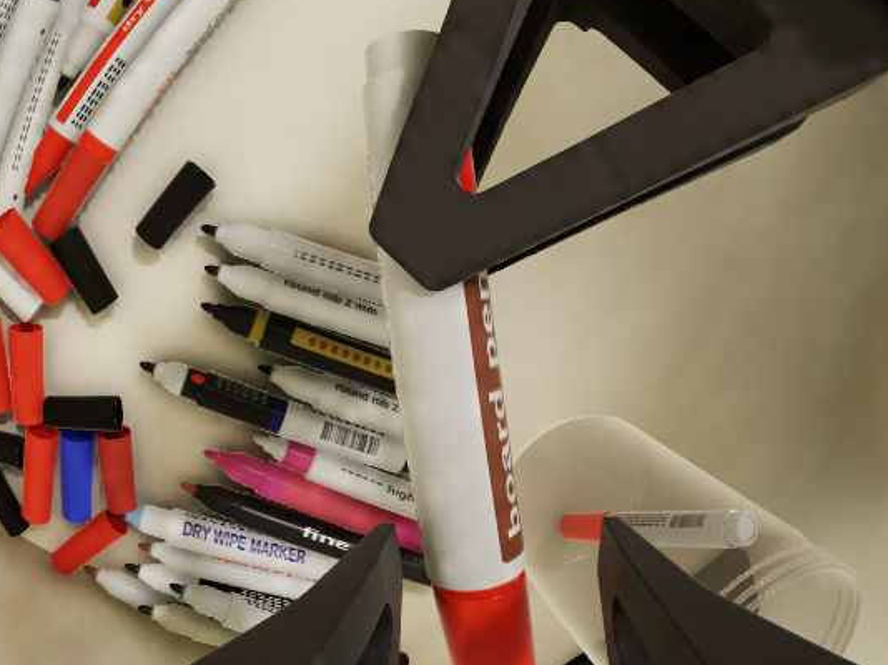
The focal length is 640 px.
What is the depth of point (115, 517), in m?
0.254
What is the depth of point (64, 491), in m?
0.231
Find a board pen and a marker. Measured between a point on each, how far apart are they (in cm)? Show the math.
Board pen: pixel (444, 474), depth ≈ 9.6 cm
Marker: pixel (331, 477), depth ≈ 27.8 cm
Gap across the image ≈ 9.1 cm
Depth gap = 27.8 - 9.6 = 18.2 cm
Straight-line distance = sqrt(gap across the image^2 + depth gap^2) = sqrt(9.1^2 + 18.2^2) = 20.3 cm
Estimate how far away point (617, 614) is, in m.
0.096
